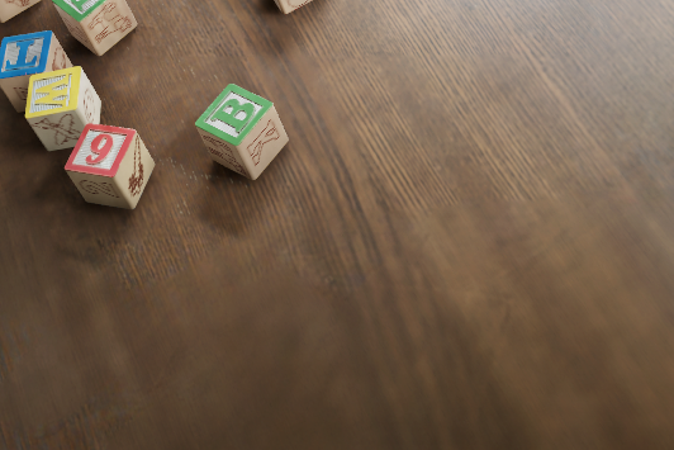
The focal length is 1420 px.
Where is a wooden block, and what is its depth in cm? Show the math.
Location: (109, 162)
Edge pixels: (74, 147), (146, 183)
Apparent span = sqrt((146 - 74)^2 + (183 - 147)^2) = 80 px
Physical span ≈ 4.2 cm
Depth = focal length * physical span / apparent span = 1420 * 4.2 / 80 = 74.5 cm
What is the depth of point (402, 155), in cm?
69.7
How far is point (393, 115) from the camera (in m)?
0.713
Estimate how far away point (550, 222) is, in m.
0.651
